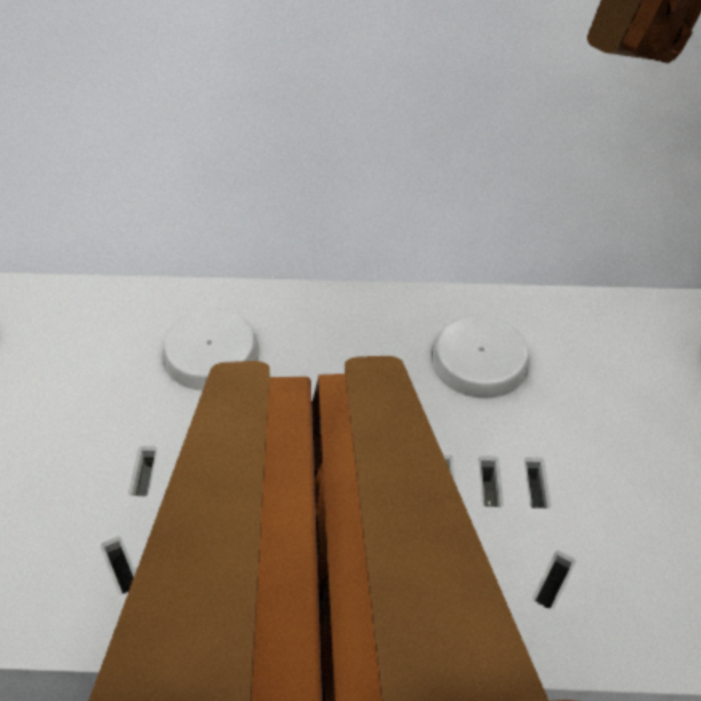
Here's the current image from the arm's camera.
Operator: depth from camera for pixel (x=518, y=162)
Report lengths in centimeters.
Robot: 21.5 centimeters
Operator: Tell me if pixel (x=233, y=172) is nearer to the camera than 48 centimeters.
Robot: yes
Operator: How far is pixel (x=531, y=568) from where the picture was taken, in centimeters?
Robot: 11.2 centimeters
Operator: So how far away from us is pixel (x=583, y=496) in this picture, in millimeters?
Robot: 119 millimeters
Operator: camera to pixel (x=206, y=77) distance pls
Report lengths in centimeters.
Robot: 23.8 centimeters
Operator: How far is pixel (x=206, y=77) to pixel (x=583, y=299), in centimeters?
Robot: 14.1 centimeters
